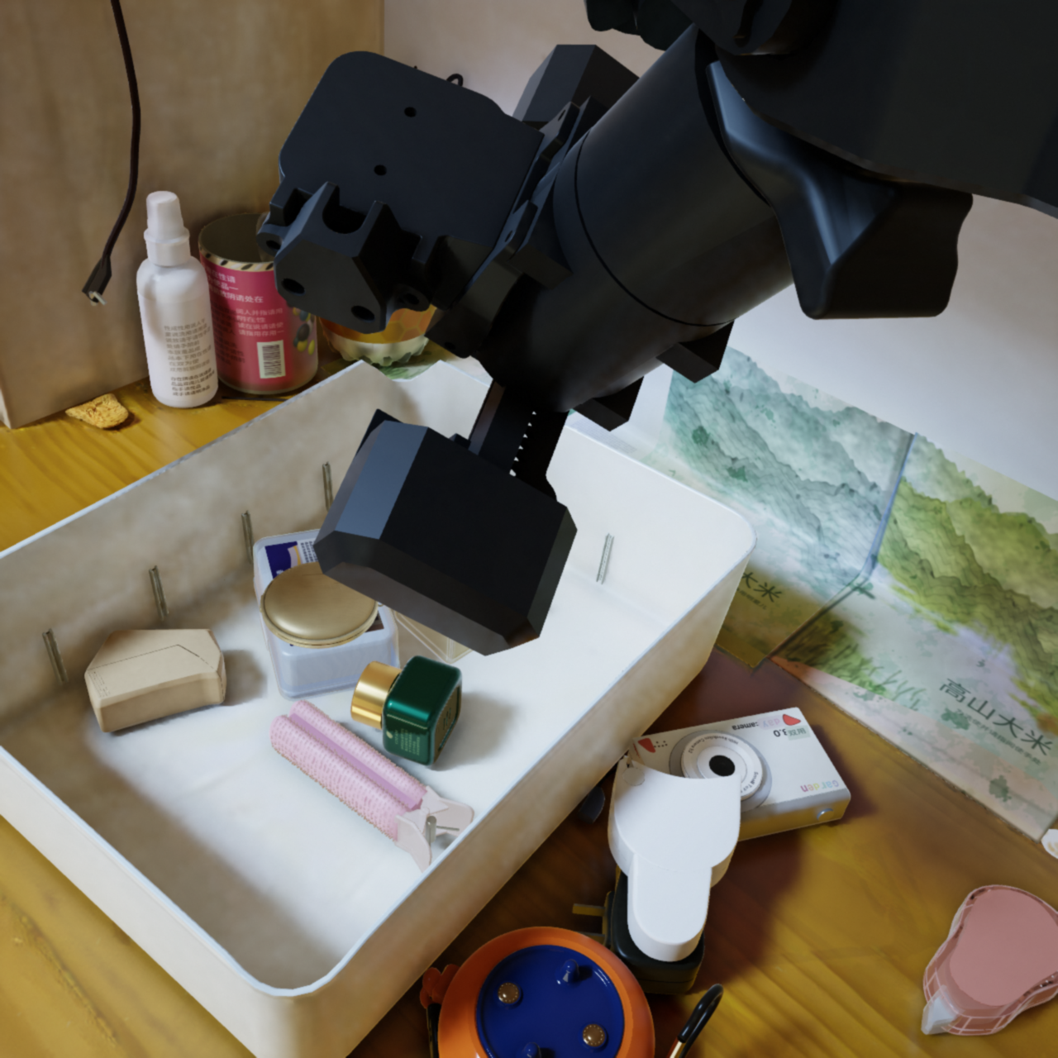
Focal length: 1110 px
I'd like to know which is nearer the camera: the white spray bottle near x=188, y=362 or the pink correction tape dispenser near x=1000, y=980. Pretty sure it's the pink correction tape dispenser.
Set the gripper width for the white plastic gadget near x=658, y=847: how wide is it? Something like 4.8 centimetres.
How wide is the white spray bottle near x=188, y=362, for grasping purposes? Somewhere near 4.2 centimetres.
